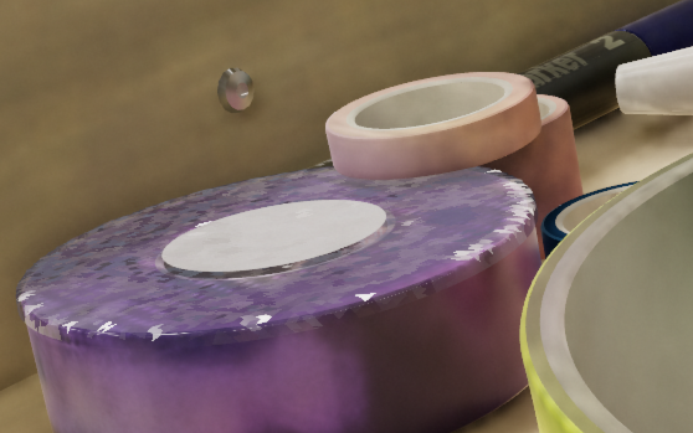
The depth at the small pale pink tape located at (483, 102) is 12 in.
The real-world distance between the small pale pink tape located at (483, 102) and the purple tape located at (302, 264) is approximately 3 in.
Looking through the camera, the purple tape located at (302, 264) is about 9 in away.
Looking at pixel (114, 431) and pixel (301, 26), the camera sits closer to pixel (114, 431).
Pixel (506, 418) sits 9 in from the camera.
In this image, the depth of pixel (104, 361) is roughly 9 in.
